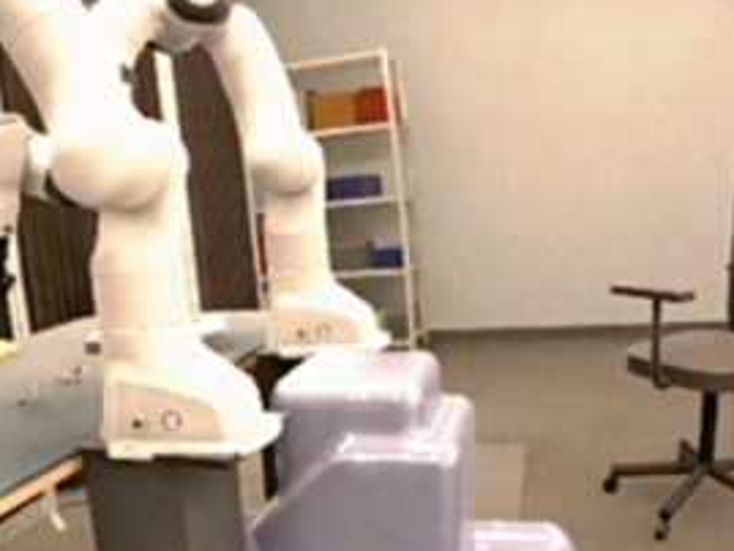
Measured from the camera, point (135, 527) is 81.4 cm away.
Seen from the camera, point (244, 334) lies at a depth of 152.7 cm.
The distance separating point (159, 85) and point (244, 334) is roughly 124.5 cm.
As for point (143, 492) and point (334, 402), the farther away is point (334, 402).
